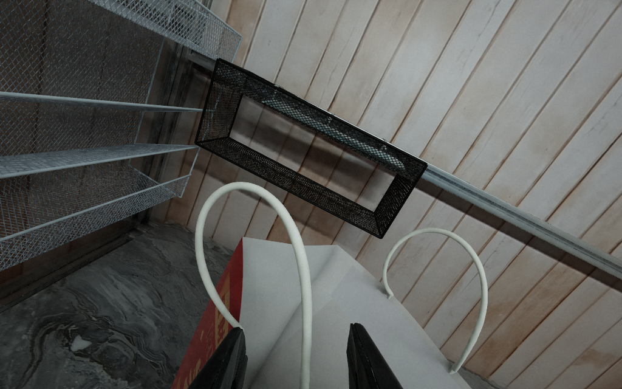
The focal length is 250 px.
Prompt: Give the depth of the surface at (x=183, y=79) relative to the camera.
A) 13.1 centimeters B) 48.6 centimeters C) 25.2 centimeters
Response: B

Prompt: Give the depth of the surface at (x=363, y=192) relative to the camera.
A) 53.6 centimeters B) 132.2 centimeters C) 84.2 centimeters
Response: A

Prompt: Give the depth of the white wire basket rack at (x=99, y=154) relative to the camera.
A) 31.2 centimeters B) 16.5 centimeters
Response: A

